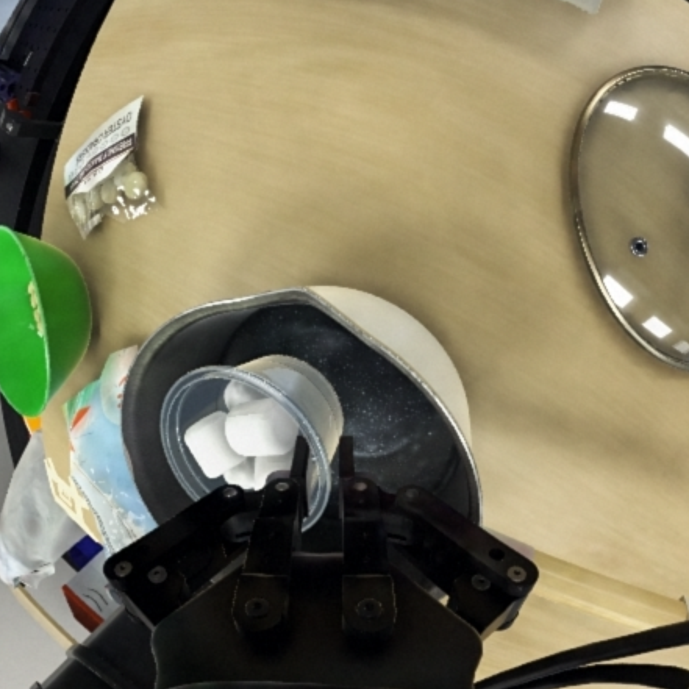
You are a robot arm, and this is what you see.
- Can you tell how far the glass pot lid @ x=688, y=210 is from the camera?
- 0.109 m
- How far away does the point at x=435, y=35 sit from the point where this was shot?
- 0.143 m
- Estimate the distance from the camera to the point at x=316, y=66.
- 0.164 m
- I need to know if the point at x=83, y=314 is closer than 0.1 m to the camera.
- nope
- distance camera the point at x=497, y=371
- 0.180 m
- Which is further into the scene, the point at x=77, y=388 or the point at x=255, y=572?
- the point at x=77, y=388
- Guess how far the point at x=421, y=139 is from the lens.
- 0.162 m
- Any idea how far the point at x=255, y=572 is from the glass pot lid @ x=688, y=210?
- 0.222 m
